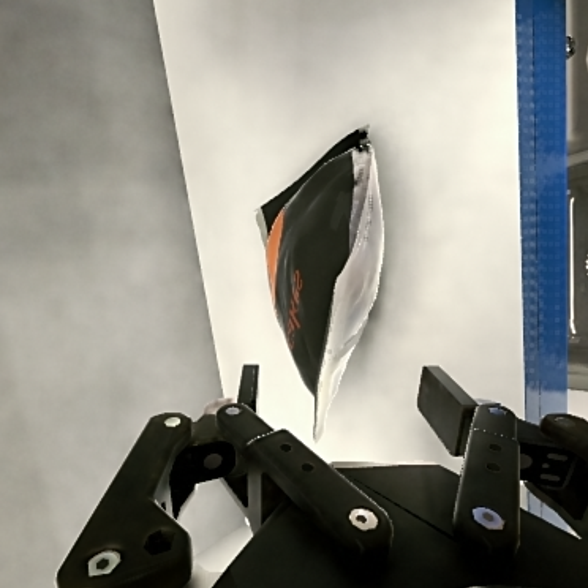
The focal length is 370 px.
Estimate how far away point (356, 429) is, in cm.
29.5
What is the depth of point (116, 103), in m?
0.37
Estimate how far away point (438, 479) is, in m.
0.10
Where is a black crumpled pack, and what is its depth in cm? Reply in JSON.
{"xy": [324, 277], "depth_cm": 19.8}
